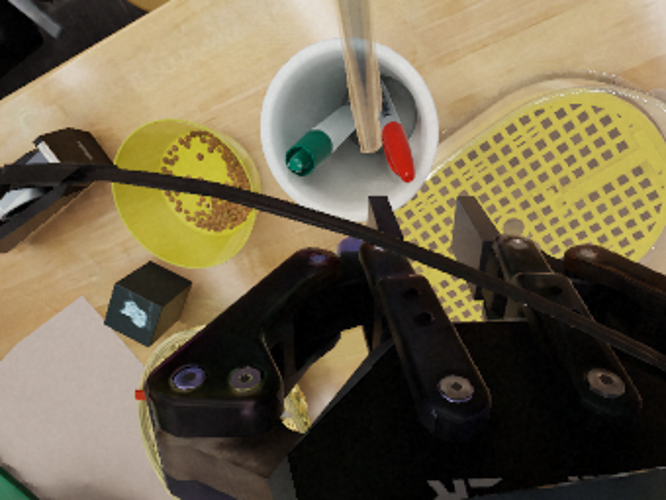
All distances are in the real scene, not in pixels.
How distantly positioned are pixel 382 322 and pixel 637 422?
0.167ft

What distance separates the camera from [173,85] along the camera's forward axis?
1.244 ft

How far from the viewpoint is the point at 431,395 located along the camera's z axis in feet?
0.242

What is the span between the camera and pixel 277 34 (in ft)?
1.128

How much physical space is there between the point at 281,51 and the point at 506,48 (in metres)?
0.167

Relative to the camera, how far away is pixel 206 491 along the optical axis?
0.089m

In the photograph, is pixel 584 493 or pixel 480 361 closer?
pixel 584 493

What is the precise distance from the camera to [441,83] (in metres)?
0.328

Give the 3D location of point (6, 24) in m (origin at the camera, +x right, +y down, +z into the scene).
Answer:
(-0.909, -0.647, 1.326)

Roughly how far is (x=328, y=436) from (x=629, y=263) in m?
0.091

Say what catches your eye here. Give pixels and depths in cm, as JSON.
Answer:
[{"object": "yellow bowl", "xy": [140, 202], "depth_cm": 39.7}]

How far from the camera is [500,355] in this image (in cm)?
8.9

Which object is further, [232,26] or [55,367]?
[55,367]

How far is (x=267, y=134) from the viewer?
0.236 meters

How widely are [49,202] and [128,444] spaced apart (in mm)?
301

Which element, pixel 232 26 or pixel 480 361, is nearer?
pixel 480 361

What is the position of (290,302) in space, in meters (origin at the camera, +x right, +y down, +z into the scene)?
(-0.009, 0.011, 0.104)

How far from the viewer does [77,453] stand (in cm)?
57.8
